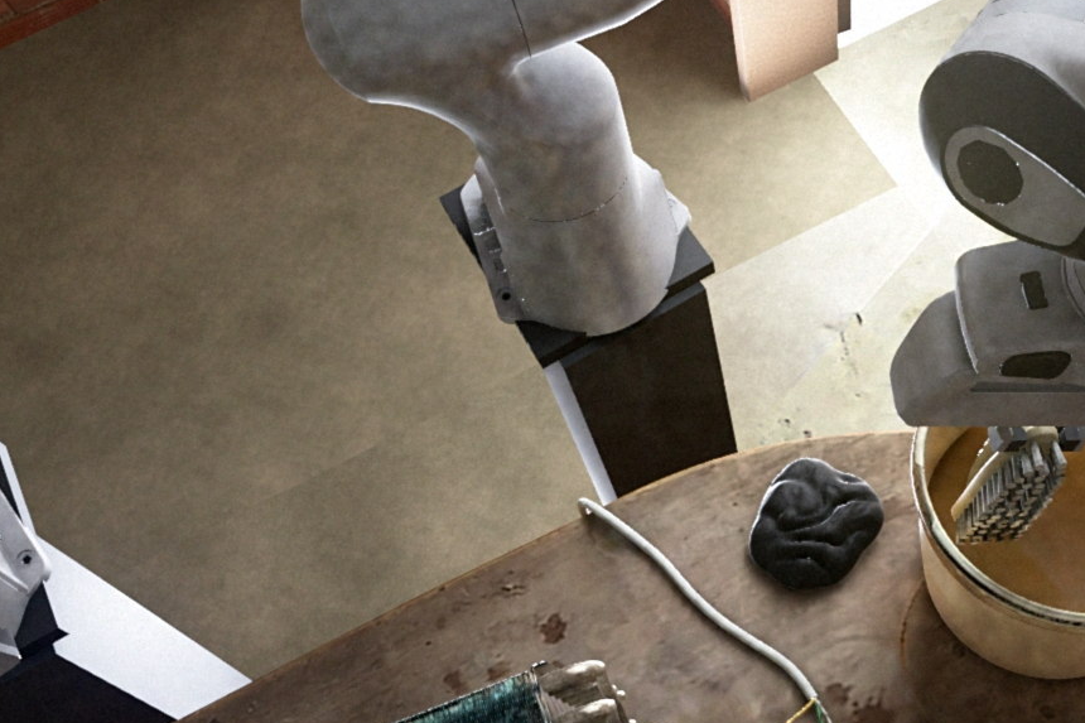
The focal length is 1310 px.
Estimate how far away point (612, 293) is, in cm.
106.5
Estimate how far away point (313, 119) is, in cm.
233.0
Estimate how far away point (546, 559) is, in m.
1.02
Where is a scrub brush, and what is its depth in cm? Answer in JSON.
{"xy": [993, 487], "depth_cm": 77.7}
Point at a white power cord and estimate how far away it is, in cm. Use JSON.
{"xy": [800, 679], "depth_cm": 94.3}
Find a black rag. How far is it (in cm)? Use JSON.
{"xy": [786, 534], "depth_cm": 97.4}
